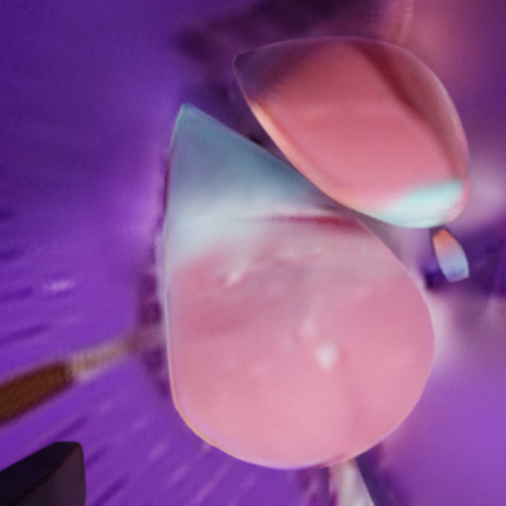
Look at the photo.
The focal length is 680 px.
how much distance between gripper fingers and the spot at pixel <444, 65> Close to 0.116 m.
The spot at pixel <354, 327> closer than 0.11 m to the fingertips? Yes.
